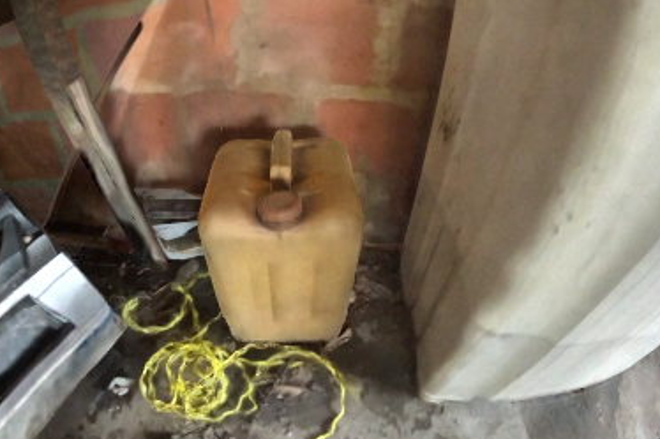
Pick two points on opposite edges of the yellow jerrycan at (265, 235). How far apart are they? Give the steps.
Physical size ≈ 22.6 cm
Opposite edges: (199, 235), (363, 235)
Apparent size = 363 - 199 = 164 px
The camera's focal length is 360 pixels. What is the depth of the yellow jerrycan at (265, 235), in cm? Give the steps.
Distance from the camera = focal length · physical size / apparent size = 360 · 22.6 / 164 = 49.6 cm
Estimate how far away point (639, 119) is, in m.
0.172
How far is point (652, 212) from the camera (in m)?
0.203
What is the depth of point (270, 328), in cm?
62.9
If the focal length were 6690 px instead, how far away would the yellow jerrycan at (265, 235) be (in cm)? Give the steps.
Distance from the camera = focal length · physical size / apparent size = 6690 · 22.6 / 164 = 921.9 cm
